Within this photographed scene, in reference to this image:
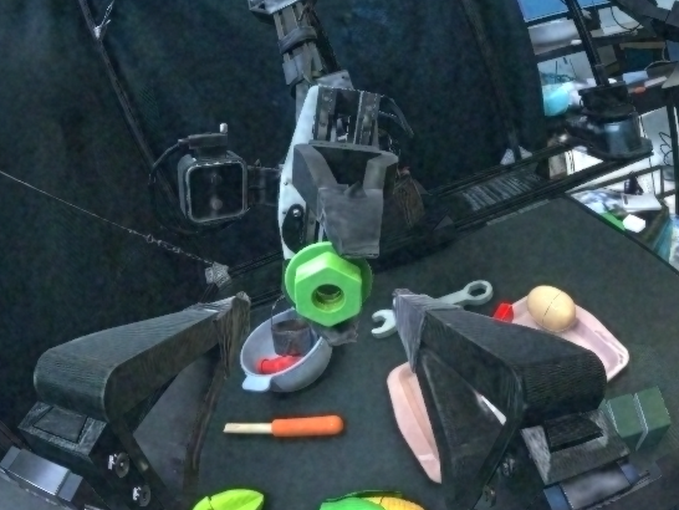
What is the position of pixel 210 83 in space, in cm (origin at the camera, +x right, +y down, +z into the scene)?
(-26.2, -34.9, 61.5)

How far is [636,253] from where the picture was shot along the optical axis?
331mm

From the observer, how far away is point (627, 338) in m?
0.25

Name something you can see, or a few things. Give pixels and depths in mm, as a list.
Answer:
- dark green block (632, 427): 161 mm
- green toy nut (306, 280): 123 mm
- orange screwdriver (326, 424): 316 mm

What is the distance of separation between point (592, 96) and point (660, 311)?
0.45m

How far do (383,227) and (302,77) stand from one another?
0.28 m

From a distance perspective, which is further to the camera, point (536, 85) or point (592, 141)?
point (536, 85)

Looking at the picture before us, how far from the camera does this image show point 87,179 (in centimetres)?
48.7

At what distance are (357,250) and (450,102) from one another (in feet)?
2.17

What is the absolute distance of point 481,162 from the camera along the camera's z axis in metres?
0.73

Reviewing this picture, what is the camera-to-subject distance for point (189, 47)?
0.57 meters

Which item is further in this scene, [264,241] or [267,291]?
[264,241]

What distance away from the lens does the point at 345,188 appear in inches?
5.57

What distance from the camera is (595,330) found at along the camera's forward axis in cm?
27.1

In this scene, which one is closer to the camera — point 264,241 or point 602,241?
point 602,241

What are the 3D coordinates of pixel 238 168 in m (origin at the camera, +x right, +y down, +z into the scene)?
(-0.070, -0.060, 0.229)

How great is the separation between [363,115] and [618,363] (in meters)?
0.30

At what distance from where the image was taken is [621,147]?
487 millimetres
